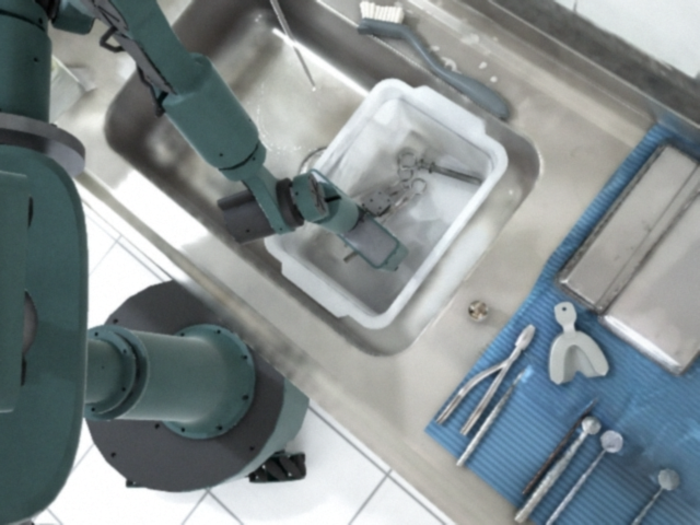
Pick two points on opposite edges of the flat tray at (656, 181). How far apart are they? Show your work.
Physical size ≈ 21.1 cm
Edges: (573, 299), (688, 155)
Apparent size = √((688 − 573)² + (299 − 155)²) = 184 px
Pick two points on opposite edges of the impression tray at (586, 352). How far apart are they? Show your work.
Physical size ≈ 8.2 cm
Edges: (565, 301), (578, 370)
Apparent size = √((578 − 565)² + (370 − 301)²) = 70 px
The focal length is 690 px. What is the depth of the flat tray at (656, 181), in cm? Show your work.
Depth = focal length × physical size ÷ apparent size = 690 × 21.1 ÷ 184 = 79.1 cm
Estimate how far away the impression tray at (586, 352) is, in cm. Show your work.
Depth = focal length × physical size ÷ apparent size = 690 × 8.2 ÷ 70 = 80.8 cm
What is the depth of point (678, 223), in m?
0.78
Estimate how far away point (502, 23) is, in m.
0.87
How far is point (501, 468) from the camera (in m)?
0.79
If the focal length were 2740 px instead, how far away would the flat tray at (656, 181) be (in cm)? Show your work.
Depth = focal length × physical size ÷ apparent size = 2740 × 21.1 ÷ 184 = 314.2 cm
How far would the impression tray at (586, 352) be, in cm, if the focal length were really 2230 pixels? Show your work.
Depth = focal length × physical size ÷ apparent size = 2230 × 8.2 ÷ 70 = 261.2 cm
